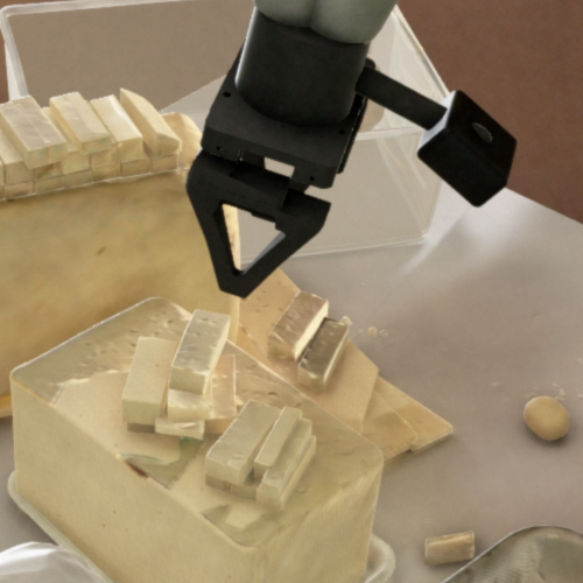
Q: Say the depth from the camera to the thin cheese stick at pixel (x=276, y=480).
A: 90cm.
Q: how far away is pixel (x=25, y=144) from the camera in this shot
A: 99cm.
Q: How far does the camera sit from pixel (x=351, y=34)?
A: 87cm.
